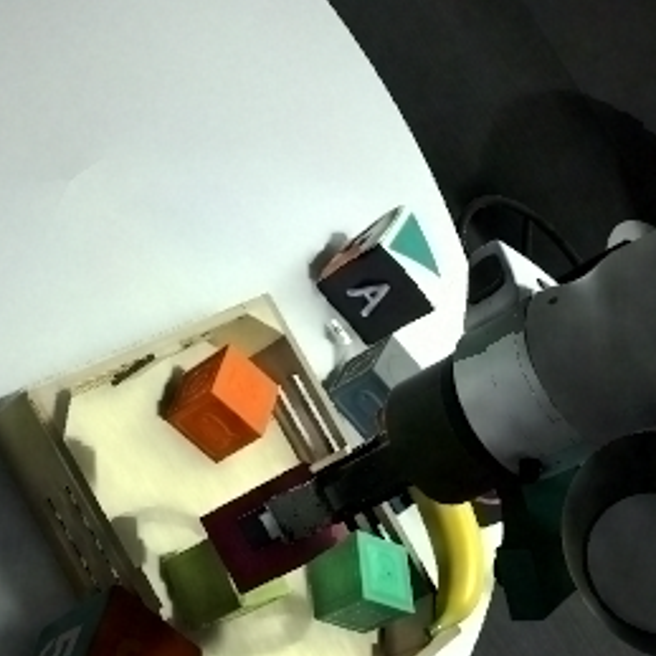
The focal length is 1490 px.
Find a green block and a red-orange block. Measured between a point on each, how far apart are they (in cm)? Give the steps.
Green block: at (363, 568), depth ≈ 108.0 cm
Red-orange block: at (198, 411), depth ≈ 107.1 cm
Gap across the image ≈ 16.5 cm
Depth gap = 108.0 - 107.1 = 0.9 cm
Total distance = sqrt(gap across the image^2 + depth gap^2) = sqrt(16.5^2 + 0.9^2) = 16.5 cm
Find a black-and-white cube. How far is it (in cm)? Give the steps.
Location: (388, 292)
Edge pixels: (342, 317), (435, 239)
Span in pixels = sqrt((435 - 342)^2 + (317 - 239)^2) = 121 px
Actual span ≈ 10.6 cm
Depth = focal length * actual span / span in pixels = 1490 * 10.6 / 121 = 130.5 cm
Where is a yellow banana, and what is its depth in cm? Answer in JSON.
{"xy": [464, 555], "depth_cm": 110.8}
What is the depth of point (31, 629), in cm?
93.7
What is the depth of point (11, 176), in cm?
109.7
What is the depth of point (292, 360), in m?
1.142
